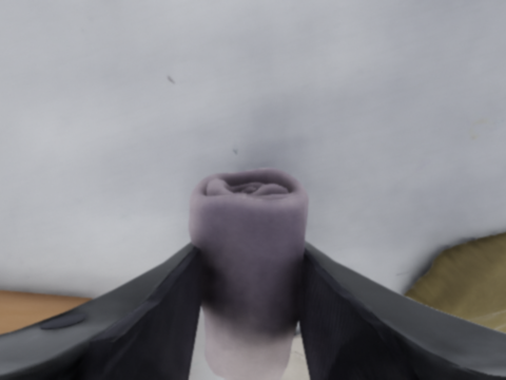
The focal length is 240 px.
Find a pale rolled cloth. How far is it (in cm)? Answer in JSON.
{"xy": [241, 338], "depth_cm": 9.8}
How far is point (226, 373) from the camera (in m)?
0.11
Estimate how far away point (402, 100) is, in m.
0.14
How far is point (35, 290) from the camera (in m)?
0.18
